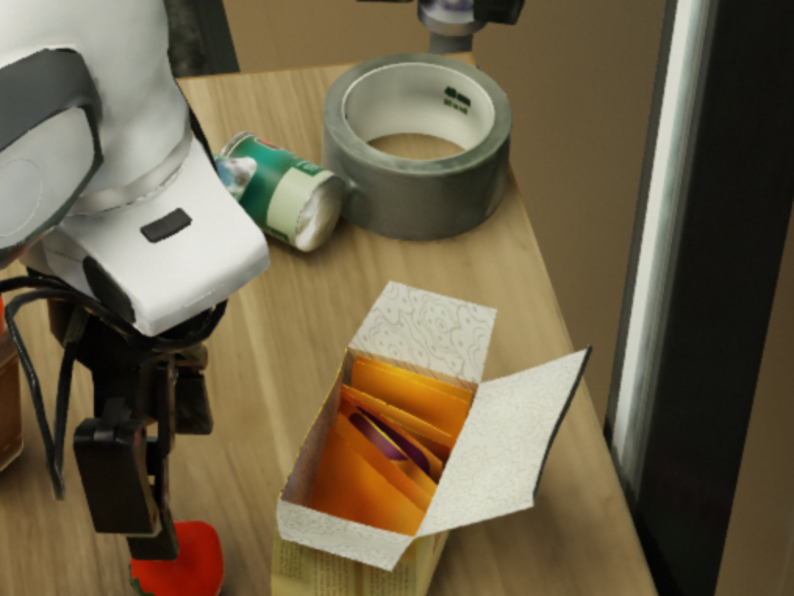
With the gripper opened to 0.062 meters, will the duct tape roll fit between the fingers? Yes or no? no
What's the z-distance of the duct tape roll from the camera, in meters? Reply in plain English. Seen from the camera, the duct tape roll lies at a depth of 1.57 meters.
Using depth, how far is the duct tape roll at (405, 210) from the open carton at (405, 327), in meters? Reply in plain English. The real-world distance between the duct tape roll at (405, 210) and the open carton at (405, 327) is approximately 0.18 meters.
